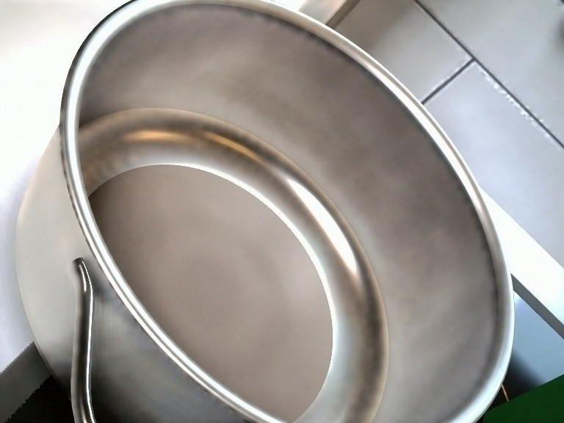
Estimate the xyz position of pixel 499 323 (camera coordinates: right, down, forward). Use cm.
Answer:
(5.3, 2.8, 20.1)

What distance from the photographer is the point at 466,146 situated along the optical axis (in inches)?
12.87

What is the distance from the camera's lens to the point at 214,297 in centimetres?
22.0

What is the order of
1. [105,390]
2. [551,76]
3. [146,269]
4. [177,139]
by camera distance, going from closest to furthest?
[105,390] < [146,269] < [177,139] < [551,76]

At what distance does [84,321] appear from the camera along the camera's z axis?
148 millimetres

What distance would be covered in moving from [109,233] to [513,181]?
0.589 ft

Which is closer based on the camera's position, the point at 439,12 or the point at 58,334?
the point at 58,334

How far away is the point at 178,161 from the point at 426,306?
8.3cm

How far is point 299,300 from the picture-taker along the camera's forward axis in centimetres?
23.7

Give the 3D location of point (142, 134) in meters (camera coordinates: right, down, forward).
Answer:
(-0.040, -0.022, 0.234)

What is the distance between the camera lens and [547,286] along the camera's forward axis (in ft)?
1.061

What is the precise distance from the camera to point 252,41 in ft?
0.728

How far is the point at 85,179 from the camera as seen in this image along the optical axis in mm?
217

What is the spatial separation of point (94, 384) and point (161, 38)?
8.8 cm

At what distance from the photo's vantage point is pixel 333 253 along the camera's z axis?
25.4 cm

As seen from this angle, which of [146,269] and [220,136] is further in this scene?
[220,136]

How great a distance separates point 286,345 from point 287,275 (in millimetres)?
23

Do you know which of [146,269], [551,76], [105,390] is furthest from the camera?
[551,76]

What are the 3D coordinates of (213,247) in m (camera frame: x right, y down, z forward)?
(-0.019, 0.010, 0.229)

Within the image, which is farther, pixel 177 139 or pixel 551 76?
pixel 551 76

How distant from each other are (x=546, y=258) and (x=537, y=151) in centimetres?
4.7

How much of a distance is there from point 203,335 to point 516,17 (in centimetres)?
16.6

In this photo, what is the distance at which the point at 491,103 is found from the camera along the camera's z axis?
12.31 inches
